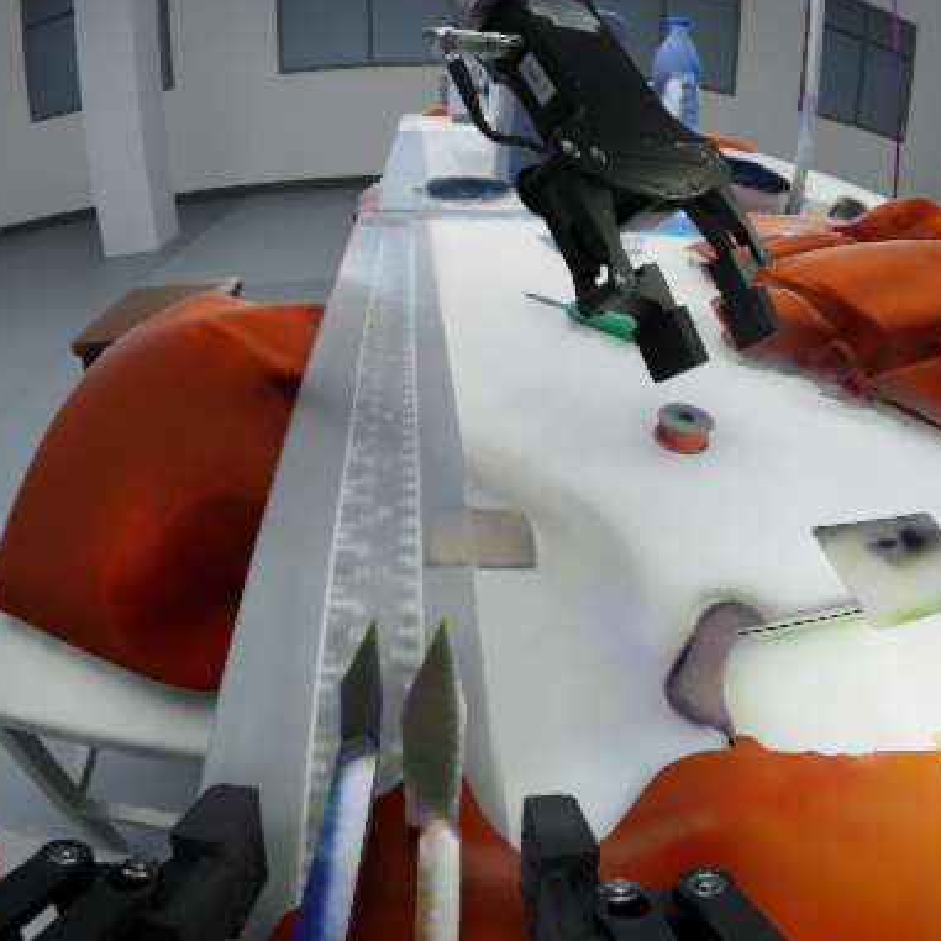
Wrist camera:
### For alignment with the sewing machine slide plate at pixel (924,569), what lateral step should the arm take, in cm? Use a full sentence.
To line the gripper up with the sewing machine slide plate at pixel (924,569), it needs to move 16.4 centimetres to the right.

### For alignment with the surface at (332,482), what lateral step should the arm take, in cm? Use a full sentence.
To line the gripper up with the surface at (332,482), it needs to move 2.7 centimetres to the left.

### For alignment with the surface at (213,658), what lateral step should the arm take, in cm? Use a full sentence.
To line the gripper up with the surface at (213,658), it needs to move 17.0 centimetres to the left.

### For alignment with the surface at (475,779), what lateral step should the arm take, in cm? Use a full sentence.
To line the gripper up with the surface at (475,779), it needs to move 1.5 centimetres to the right.

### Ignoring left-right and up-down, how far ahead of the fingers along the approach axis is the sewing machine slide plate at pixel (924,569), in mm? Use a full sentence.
Looking down the gripper's axis, the fingertips are behind the sewing machine slide plate at pixel (924,569) by 67 millimetres.

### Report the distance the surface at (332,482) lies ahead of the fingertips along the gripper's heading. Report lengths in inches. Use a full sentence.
The along-axis distance from the fingertips to the surface at (332,482) works out to 4.1 inches.

